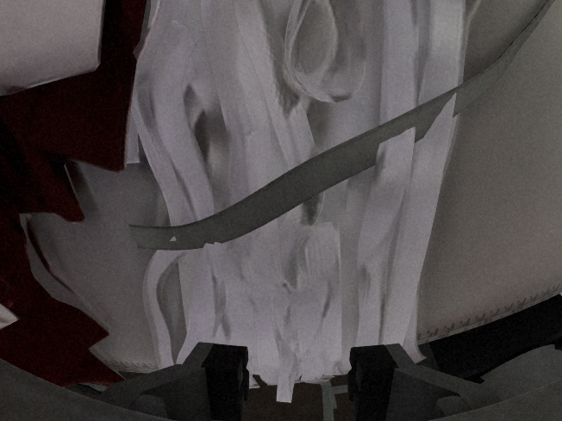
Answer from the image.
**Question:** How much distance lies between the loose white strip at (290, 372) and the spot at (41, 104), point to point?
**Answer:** 15.2 cm.

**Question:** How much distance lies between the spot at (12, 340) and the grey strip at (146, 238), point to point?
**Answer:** 10.2 cm.

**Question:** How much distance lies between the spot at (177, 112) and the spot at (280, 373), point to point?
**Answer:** 12.4 cm.

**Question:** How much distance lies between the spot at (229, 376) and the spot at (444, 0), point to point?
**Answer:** 11.9 cm.

